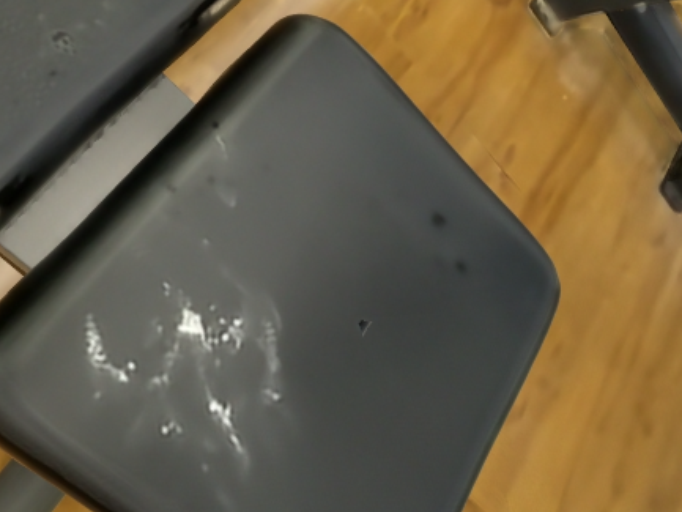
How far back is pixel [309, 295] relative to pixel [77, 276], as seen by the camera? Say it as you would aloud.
Forty-two millimetres.
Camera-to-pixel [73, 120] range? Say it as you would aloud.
Two hundred fifty millimetres.
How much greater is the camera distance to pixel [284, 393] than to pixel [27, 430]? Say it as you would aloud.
Forty-five millimetres.
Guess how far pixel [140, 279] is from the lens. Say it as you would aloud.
Two hundred fifty-two millimetres.
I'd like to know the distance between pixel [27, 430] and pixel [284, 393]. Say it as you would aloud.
Ninety-four millimetres.
